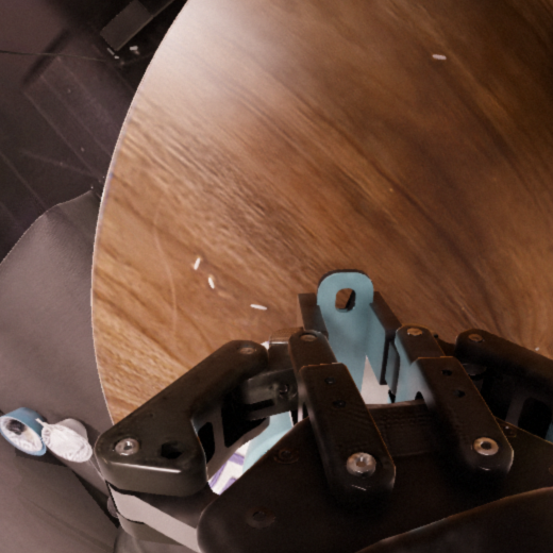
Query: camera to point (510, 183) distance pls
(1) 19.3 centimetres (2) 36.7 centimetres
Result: (1)
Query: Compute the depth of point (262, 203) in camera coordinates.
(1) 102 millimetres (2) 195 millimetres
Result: (2)
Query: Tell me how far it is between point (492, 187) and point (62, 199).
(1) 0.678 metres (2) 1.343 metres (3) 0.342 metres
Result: (2)
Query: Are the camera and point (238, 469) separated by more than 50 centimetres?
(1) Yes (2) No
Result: (2)
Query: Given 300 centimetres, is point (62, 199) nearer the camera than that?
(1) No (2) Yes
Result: (2)
